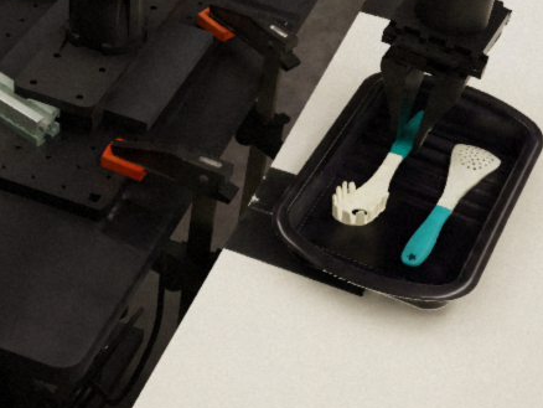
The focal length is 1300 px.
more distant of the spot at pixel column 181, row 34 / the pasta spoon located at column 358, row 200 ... the spot at pixel column 181, row 34
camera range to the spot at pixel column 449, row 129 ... 1063 mm
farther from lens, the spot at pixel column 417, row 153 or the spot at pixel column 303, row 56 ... the spot at pixel column 303, row 56
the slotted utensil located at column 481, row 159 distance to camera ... 1024 mm
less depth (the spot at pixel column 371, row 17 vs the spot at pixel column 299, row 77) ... the spot at pixel column 371, row 17
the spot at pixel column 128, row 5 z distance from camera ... 1039 mm
